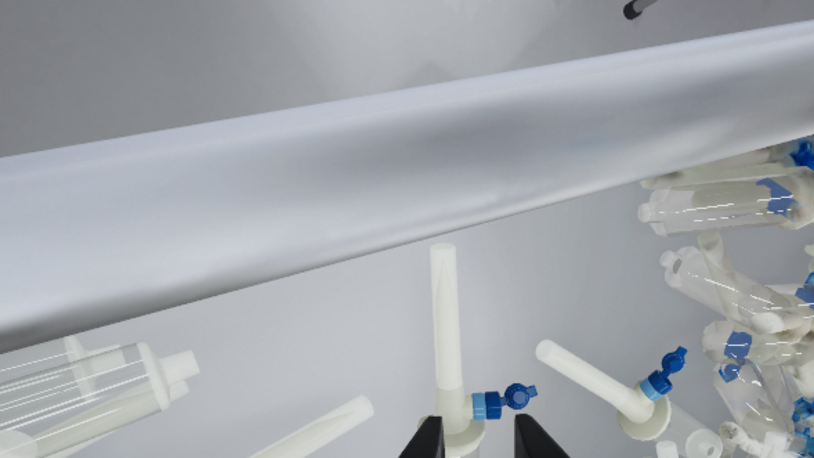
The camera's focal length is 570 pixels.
The spot at pixel (709,242) is the target. How far do I shift sideways and vertically to align? Give it in cm. Return JSON. Use signs: + is right and up.
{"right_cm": 6.8, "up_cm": 1.8}
Find the left/right offset of the drip chamber near (449,397) relative to the tips of the gripper. Give it in cm. Return JSON. Use signs: + is right.
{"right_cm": -0.6}
How far in the gripper's pointing direction does the drip chamber near (449,397) lie beyond the fingertips? Give it in cm. Return JSON.
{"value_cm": 2.6}
